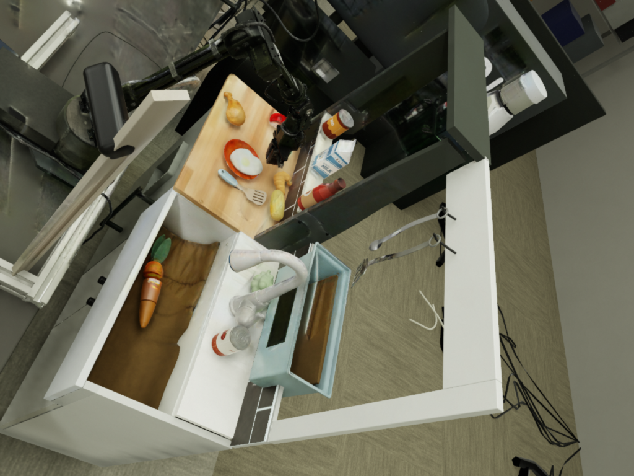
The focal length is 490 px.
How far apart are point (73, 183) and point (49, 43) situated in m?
0.279

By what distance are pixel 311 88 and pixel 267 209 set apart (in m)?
0.561

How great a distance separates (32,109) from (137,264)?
28.5cm

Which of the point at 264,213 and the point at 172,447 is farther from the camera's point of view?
the point at 264,213

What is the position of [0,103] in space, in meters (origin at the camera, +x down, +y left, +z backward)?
(-0.195, 0.458, -0.714)

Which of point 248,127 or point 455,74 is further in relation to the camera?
point 248,127

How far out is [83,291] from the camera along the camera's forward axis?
1.144 meters

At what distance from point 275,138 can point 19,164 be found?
1.599ft

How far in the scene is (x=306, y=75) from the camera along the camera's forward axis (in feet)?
4.771

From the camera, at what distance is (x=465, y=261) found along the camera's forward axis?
659 millimetres

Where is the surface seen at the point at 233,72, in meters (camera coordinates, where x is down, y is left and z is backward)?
(-0.497, 0.253, -1.488)

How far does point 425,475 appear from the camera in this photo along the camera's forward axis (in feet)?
6.460

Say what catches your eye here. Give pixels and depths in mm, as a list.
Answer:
- red orange cylindrical container (344, 123): 1068 mm
- brown chicken drumstick (235, 111): 1076 mm
- steel spoon (375, 246): 788 mm
- light blue bin (296, 351): 891 mm

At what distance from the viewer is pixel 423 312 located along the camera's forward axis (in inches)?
93.77

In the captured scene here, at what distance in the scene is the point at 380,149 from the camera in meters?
2.420

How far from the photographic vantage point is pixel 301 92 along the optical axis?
894mm

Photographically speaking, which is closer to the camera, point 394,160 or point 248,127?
point 248,127

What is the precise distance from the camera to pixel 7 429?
1033 millimetres
